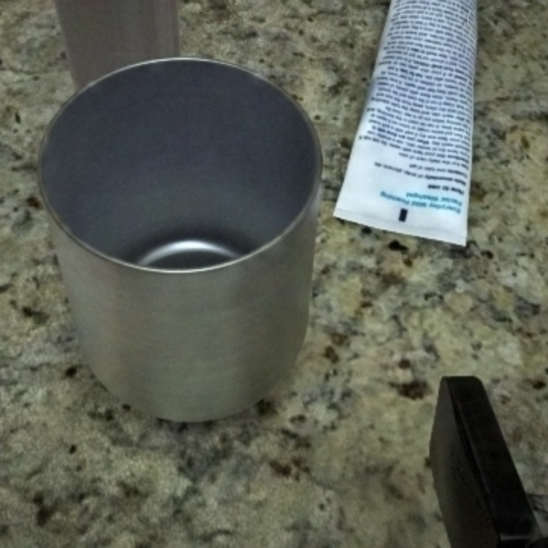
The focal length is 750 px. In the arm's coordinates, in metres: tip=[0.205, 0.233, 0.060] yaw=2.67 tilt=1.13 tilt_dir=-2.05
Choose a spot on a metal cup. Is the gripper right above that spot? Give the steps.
Metal cup: at (218, 206)
Going straight down, the gripper lands at: (219, 523)
Offset right in the picture: about -0.004 m
Offset up in the picture: about 0.113 m
Picture right, in the arm's axes = (cos(yaw), sin(yaw)) = (cos(2.67), sin(2.67)) = (-0.891, 0.454)
Picture up, in the arm's axes = (-sin(yaw), cos(yaw)) = (-0.454, -0.891)
Move = offset right * picture right + offset up * picture up = -0.004 * (-0.891, 0.454) + 0.113 * (-0.454, -0.891) = (-0.048, -0.102) m
Target = tip + move = (0.205, 0.233) + (-0.048, -0.102) = (0.157, 0.131) m
Distance to move = sqrt((-0.048)^2 + (-0.102)^2) = 0.113 m
Lined up (within 0.02 m)? 0.113 >= 0.02, so no
